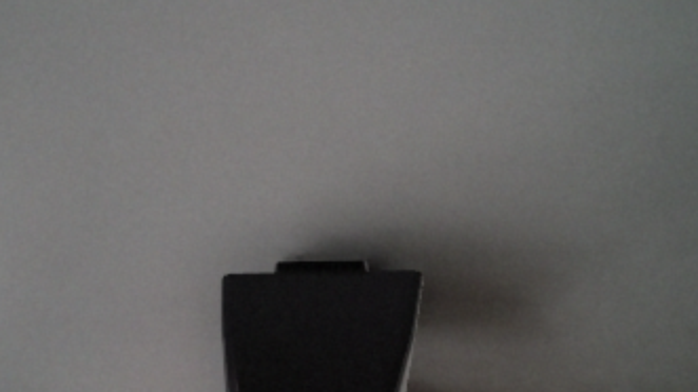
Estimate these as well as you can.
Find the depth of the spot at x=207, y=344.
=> roughly 69 mm
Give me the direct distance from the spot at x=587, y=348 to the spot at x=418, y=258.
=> roughly 26 mm
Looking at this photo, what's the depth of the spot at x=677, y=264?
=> roughly 64 mm
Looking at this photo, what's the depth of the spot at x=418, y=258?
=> roughly 61 mm
